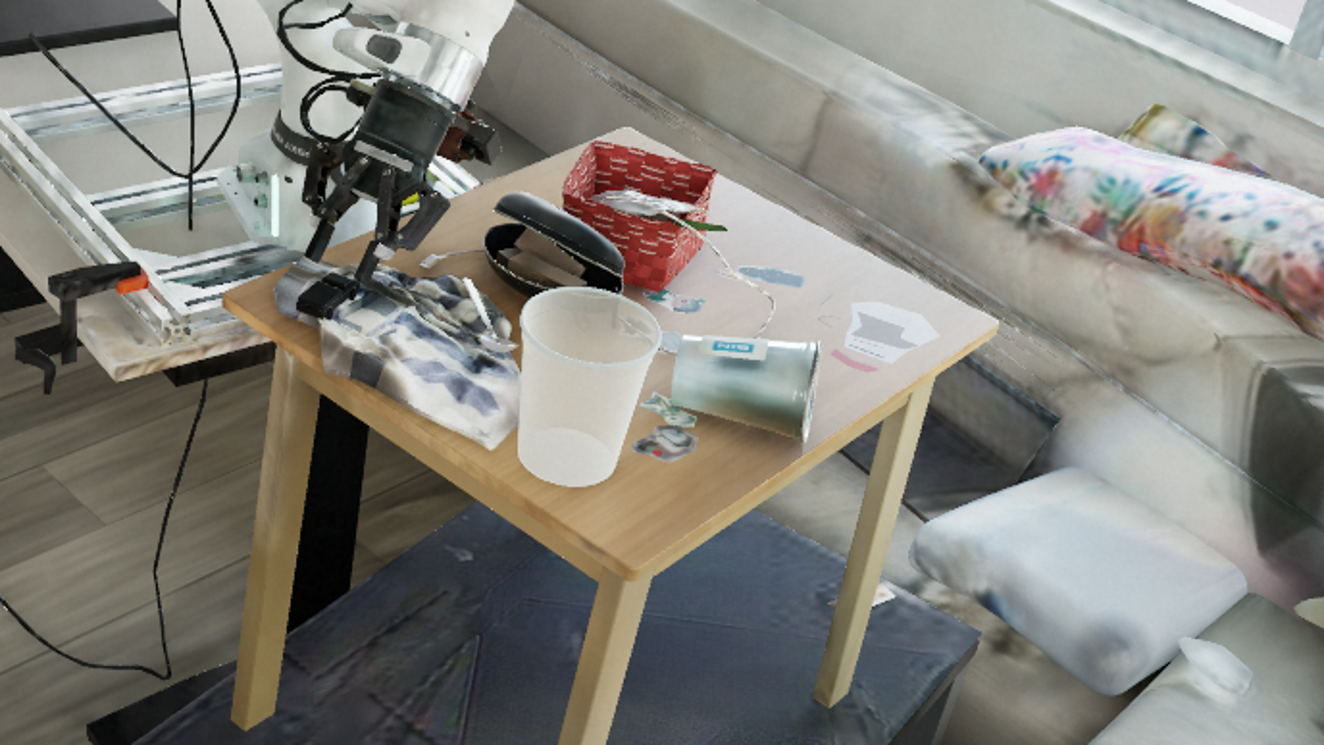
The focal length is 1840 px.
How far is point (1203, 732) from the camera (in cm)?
216.7
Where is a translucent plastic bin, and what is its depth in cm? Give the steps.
Position in the image: (584, 359)
Edge pixels: (536, 475), (604, 290)
Size in the image = √((604 - 536)² + (475 - 290)²) = 197 px
Actual size ≈ 16.5 cm
Distance from the camera = focal length × actual size / size in the image = 1840 × 16.5 / 197 = 154.1 cm
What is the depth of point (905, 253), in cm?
292.6
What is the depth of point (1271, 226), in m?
2.565
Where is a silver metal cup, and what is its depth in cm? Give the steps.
Position in the image: (736, 387)
Edge pixels: (674, 368), (815, 392)
Size in the image = √((815 - 674)² + (392 - 368)²) = 143 px
Actual size ≈ 12.7 cm
Distance from the camera = focal length × actual size / size in the image = 1840 × 12.7 / 143 = 163.4 cm
